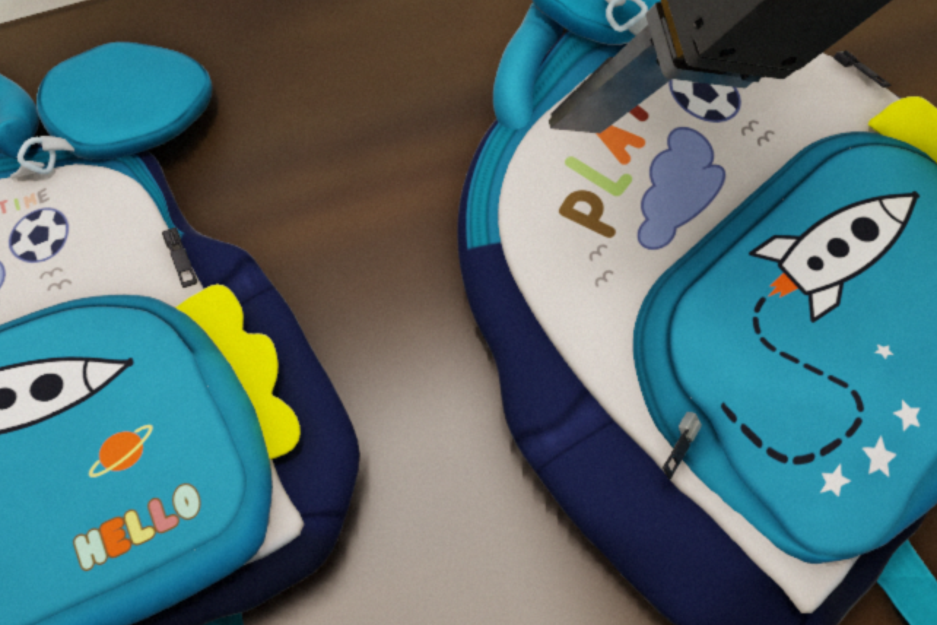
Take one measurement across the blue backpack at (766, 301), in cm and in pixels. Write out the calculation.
True size ≈ 27.0 cm
Edge pixels: (592, 543), (914, 96)
Size in pixels = √((914 − 592)² + (543 − 96)²) = 551 px
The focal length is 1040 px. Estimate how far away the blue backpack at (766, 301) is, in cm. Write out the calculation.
Depth = focal length × true size / size in pixels = 1040 × 27.0 / 551 = 51.0 cm
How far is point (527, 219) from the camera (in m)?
0.532
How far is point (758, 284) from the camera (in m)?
0.485
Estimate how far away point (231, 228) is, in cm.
57.5
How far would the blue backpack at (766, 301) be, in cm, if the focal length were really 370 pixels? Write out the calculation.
Depth = focal length × true size / size in pixels = 370 × 27.0 / 551 = 18.1 cm
